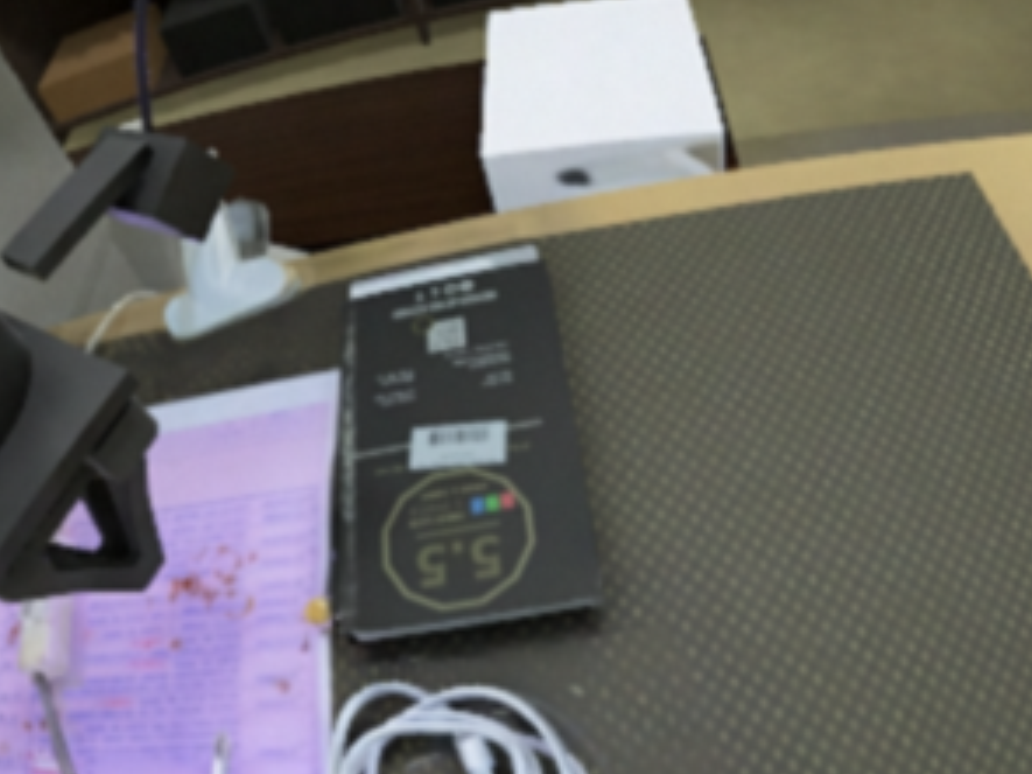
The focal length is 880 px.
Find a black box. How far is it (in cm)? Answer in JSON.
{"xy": [477, 541], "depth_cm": 31.4}
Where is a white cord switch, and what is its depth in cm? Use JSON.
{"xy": [47, 635], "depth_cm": 32.7}
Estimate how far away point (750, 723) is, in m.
0.280
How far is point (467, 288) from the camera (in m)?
0.377
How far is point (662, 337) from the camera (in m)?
0.368
